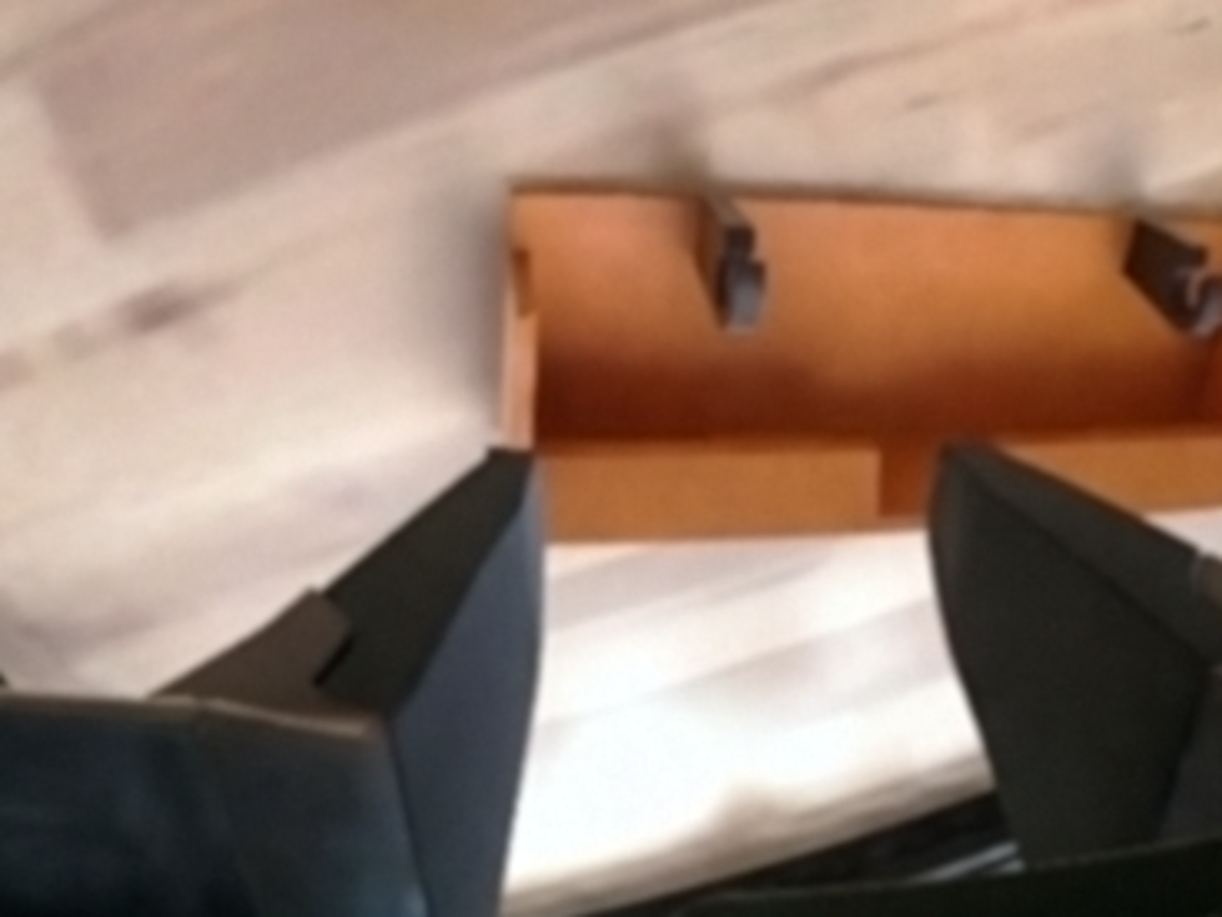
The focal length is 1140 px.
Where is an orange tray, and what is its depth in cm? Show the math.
Pixel: (689, 297)
Opposite edges: (904, 534), (914, 199)
Span in the image = √((914 - 904)² + (534 - 199)²) = 335 px
True span ≈ 5.9 cm
Distance from the camera = focal length · true span / span in the image = 1140 · 5.9 / 335 = 20.1 cm
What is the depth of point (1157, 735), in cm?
6.3
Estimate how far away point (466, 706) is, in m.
0.073
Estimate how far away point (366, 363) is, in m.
0.196
